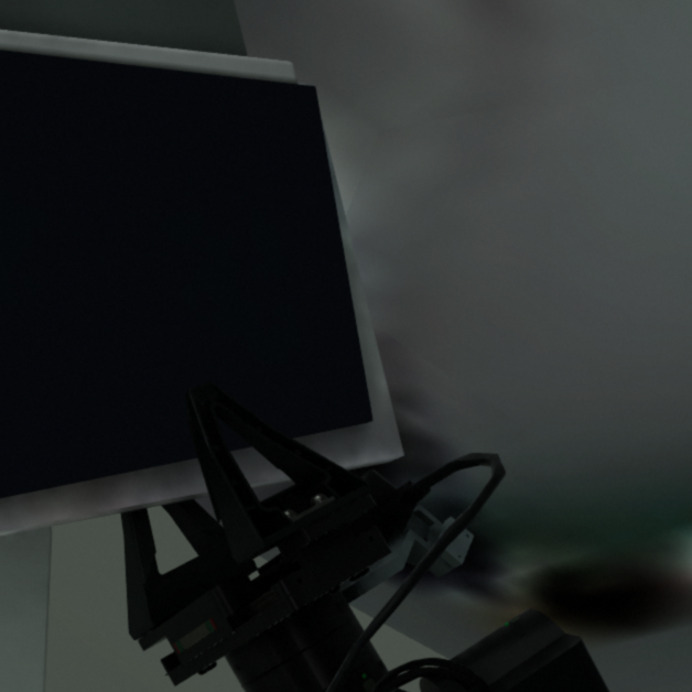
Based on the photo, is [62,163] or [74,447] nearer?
[74,447]

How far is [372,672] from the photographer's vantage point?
1.729 feet

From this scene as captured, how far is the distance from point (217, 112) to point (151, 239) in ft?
0.290

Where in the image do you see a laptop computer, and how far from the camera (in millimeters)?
(112, 202), 582 millimeters

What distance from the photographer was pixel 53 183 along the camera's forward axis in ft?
1.845

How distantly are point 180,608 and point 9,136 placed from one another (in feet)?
0.725

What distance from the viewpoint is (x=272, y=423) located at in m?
0.611

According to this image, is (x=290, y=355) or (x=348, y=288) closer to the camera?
(x=290, y=355)

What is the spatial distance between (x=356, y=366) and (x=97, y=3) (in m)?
0.224

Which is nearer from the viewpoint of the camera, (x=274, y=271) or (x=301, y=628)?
(x=301, y=628)

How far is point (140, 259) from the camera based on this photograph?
584 mm

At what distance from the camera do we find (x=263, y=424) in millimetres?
544

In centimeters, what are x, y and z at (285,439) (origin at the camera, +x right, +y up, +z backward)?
(-2.6, -4.0, -54.3)

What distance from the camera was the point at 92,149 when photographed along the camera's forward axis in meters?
0.582

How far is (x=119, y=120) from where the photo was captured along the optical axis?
597 millimetres

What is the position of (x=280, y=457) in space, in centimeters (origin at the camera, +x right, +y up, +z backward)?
(-2.8, -4.8, -54.0)

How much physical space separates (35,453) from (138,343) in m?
0.076

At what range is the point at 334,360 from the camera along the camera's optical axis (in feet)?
2.134
